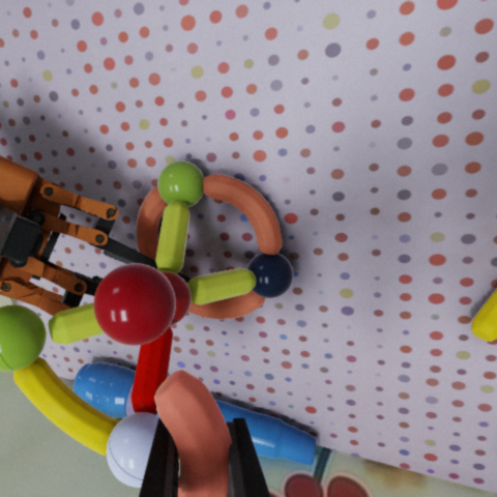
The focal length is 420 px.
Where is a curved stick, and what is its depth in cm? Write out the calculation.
Location: (263, 225)
Edge pixels: (213, 174), (281, 243)
Size in the image = √((281 − 213)² + (243 − 174)²) = 97 px
True size ≈ 7.0 cm
Distance from the camera = focal length × true size ÷ size in the image = 420 × 7.0 ÷ 97 = 30.3 cm
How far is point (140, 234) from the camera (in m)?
0.338
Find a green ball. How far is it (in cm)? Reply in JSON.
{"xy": [17, 340], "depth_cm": 20.9}
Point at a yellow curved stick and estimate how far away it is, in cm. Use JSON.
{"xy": [40, 379], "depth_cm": 22.7}
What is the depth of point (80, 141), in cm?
34.5
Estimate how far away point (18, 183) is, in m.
0.258
